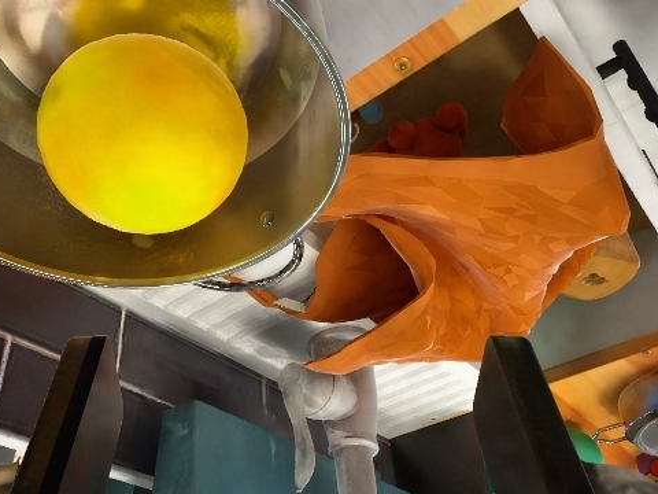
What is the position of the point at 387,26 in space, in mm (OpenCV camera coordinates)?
(21, -81, 254)

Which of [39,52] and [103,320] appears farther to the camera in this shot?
[103,320]

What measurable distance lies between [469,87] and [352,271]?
0.136 metres

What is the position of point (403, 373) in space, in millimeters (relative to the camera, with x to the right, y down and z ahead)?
(54, 93, 506)

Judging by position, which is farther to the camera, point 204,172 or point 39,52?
point 39,52

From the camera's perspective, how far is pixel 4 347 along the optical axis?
32.4 centimetres

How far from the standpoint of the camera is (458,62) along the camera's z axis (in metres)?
0.403

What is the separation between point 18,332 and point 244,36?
201 mm

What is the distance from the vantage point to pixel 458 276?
0.372 meters

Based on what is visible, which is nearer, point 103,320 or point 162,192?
point 162,192

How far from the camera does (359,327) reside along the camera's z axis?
1.473 ft

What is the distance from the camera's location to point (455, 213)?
312mm

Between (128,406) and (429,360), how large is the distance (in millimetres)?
179

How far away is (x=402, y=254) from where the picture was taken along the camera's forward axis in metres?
0.346

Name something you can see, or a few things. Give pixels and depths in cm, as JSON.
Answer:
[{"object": "gray faucet lever", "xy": [314, 402], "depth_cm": 39.2}, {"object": "orange towel", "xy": [469, 244], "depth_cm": 33.5}, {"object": "yellow rounded ovoid", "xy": [125, 122], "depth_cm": 18.8}]

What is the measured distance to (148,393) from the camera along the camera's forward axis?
0.390 meters

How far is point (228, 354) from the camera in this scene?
462 mm

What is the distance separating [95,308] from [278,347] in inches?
5.12
